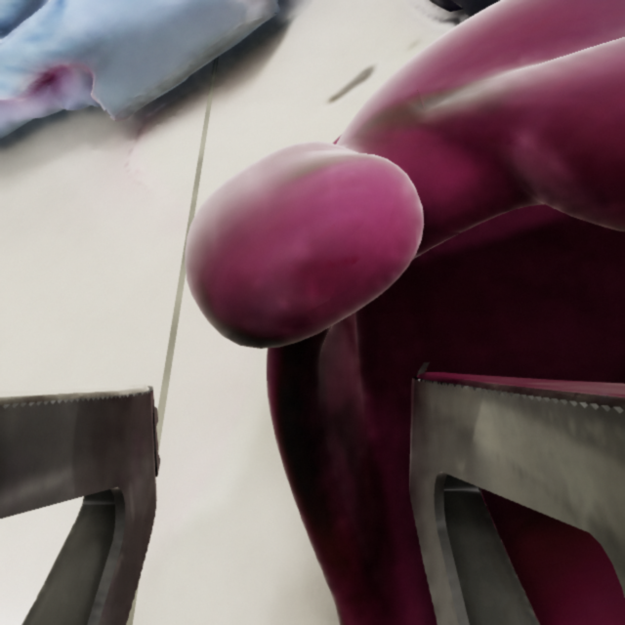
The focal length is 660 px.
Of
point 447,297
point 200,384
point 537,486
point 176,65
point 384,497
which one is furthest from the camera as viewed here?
point 176,65

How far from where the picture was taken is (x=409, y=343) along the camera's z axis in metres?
0.120

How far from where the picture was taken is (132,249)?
0.210 meters

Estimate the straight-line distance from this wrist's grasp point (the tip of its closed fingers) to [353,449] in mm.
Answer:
10

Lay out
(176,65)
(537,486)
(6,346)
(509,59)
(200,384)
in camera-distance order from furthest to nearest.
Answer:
(176,65), (6,346), (200,384), (509,59), (537,486)

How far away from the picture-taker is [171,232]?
207mm

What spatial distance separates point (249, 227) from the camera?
5.2cm

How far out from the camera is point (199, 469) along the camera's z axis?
0.142 m

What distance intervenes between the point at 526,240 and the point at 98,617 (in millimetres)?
95

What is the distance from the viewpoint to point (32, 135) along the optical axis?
0.311 metres

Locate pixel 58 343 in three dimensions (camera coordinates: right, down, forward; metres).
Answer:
(-0.074, 0.009, 0.194)

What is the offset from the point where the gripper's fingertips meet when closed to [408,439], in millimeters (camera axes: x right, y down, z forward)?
(19, 5, 15)

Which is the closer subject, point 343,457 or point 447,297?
point 343,457

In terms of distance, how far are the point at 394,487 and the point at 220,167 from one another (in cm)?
14.8

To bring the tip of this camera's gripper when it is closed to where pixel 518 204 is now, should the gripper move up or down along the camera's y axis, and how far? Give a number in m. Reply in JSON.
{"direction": "up", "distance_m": 0.026}

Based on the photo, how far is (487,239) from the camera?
0.420 ft

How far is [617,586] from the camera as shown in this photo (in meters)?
0.082

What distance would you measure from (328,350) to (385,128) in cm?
2.8

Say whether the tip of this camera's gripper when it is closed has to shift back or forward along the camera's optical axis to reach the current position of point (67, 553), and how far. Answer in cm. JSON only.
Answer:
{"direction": "back", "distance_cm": 1.9}

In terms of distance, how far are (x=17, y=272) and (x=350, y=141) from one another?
7.25 inches

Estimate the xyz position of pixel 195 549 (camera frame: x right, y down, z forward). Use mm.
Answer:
(-23, 46, 130)

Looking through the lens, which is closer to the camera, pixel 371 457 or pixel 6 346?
pixel 371 457

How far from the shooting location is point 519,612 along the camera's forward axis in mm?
68

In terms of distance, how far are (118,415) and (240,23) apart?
220 mm

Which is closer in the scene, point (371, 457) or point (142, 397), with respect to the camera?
point (142, 397)

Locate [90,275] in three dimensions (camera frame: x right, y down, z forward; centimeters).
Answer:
(-7.0, -1.2, 21.1)

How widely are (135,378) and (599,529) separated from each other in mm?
147
